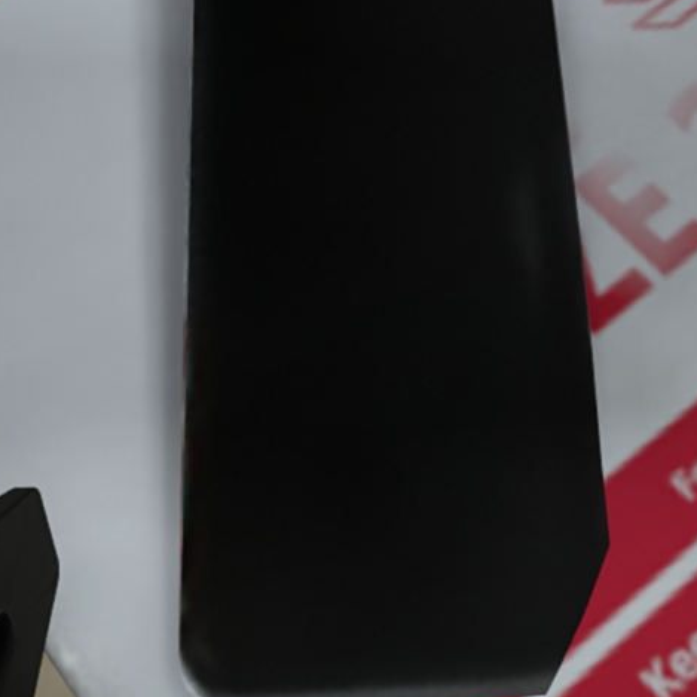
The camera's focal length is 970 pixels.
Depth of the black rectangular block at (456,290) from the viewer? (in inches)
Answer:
That's 7.3 in.
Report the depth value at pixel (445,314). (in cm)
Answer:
18.5 cm from the camera.
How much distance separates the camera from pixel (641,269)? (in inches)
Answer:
The camera is 7.5 in from pixel (641,269).
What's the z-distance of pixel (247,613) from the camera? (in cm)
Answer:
17.3 cm or so.
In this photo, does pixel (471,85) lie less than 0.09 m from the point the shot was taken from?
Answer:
No
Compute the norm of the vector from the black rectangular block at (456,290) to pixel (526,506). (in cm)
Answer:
Just about 4.3 cm.
